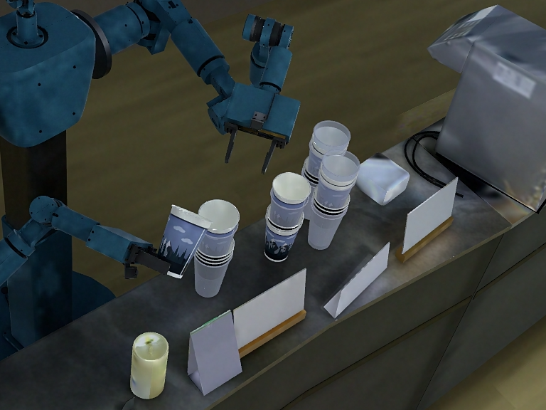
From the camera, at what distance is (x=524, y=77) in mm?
2355

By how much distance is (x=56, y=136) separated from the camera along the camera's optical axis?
91.86 inches

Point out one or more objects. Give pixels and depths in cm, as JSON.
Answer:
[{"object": "folded sign", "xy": [211, 361], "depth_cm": 202.5}, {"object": "grey box machine", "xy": [532, 84], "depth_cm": 235.3}, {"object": "white sign", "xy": [266, 314], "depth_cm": 211.1}]

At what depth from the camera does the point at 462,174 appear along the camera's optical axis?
2.646 meters

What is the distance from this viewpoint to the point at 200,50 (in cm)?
228.8

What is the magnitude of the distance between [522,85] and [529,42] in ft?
0.444

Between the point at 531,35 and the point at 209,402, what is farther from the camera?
the point at 531,35

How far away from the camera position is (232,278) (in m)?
2.270

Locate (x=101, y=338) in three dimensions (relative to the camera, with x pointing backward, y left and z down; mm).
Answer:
(-2101, 382, 297)

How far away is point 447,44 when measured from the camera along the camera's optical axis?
2.438 metres

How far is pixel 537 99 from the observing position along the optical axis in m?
2.368

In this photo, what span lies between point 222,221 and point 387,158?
62.5 centimetres

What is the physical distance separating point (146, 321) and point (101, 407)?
0.241 meters

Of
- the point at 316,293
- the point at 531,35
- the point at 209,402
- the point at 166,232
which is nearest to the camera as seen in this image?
the point at 166,232

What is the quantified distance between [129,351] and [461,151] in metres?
1.099

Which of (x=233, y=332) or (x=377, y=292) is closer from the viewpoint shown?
(x=233, y=332)

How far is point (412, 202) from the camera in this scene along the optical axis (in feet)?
8.329

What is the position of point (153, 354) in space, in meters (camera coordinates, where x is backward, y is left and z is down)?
(-1.935, 0.245, 0.308)
